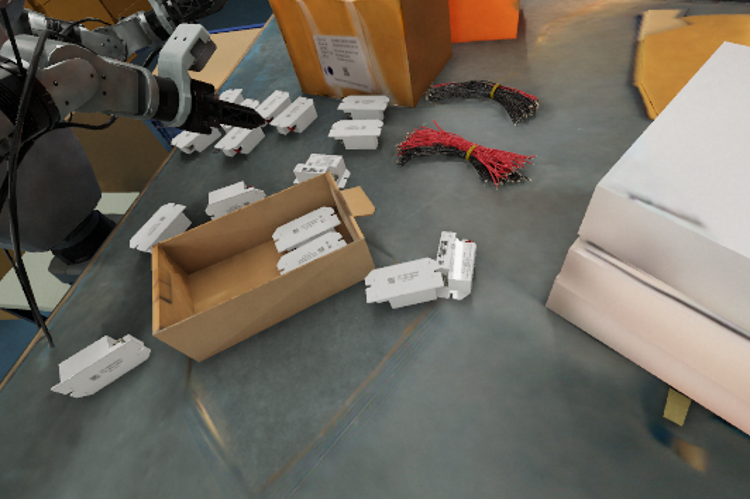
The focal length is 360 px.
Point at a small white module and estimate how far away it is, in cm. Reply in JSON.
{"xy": [76, 374], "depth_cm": 37.2}
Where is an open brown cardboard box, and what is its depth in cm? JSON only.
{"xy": [202, 306], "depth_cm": 44.3}
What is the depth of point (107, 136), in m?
1.646
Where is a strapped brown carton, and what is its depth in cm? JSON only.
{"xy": [388, 45], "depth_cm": 55.0}
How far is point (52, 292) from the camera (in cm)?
84.0
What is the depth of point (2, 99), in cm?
27.4
